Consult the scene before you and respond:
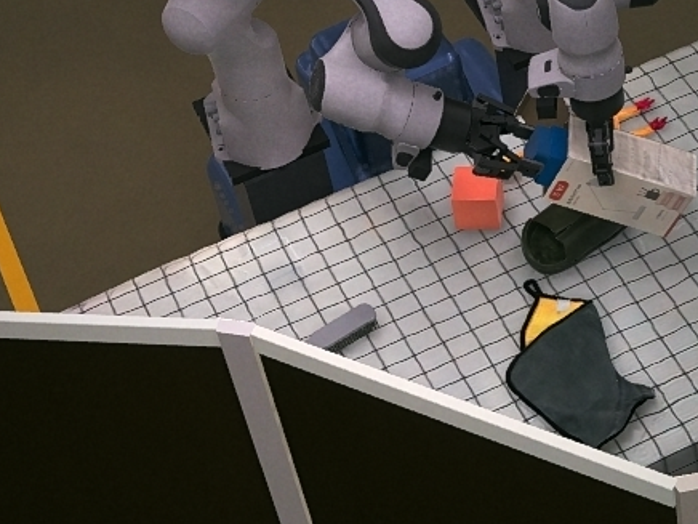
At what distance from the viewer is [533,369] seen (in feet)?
9.885

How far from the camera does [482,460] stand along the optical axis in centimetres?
208.1

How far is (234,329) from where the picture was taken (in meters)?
2.137

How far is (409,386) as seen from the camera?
2.052 m

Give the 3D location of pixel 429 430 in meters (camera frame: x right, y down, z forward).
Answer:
(0.080, 0.167, 2.088)

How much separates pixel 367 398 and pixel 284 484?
26.6 cm

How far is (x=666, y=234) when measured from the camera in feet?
9.861

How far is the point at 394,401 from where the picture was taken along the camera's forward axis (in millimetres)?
2074

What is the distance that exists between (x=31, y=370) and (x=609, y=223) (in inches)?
44.93

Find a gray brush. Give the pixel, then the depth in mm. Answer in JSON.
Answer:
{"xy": [338, 329], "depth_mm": 3098}

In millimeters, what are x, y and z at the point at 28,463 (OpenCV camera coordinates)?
(-371, 233, 2427)

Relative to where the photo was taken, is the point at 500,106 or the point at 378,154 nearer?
the point at 500,106

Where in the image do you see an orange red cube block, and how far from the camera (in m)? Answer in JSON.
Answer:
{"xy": [481, 207], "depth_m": 3.181}

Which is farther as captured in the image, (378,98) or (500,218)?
(500,218)

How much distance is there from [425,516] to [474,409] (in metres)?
0.251

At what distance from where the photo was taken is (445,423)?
2061mm

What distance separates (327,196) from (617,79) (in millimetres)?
778

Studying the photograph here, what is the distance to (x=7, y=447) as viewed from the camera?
2.411 m

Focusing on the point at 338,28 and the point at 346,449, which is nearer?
the point at 346,449
